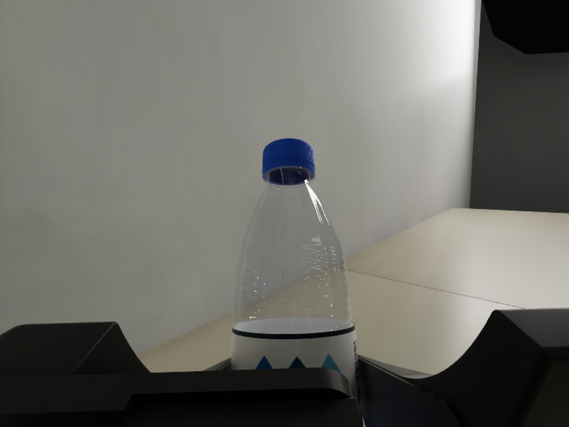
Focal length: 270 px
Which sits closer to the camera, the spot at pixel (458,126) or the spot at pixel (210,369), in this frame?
The spot at pixel (210,369).

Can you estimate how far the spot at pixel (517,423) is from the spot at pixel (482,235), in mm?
1028 millimetres.

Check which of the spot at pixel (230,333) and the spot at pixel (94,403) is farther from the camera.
The spot at pixel (230,333).

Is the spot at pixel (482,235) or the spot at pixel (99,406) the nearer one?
The spot at pixel (99,406).

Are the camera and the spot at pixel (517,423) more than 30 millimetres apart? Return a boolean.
True

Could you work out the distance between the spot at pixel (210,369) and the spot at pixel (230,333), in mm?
276 millimetres.

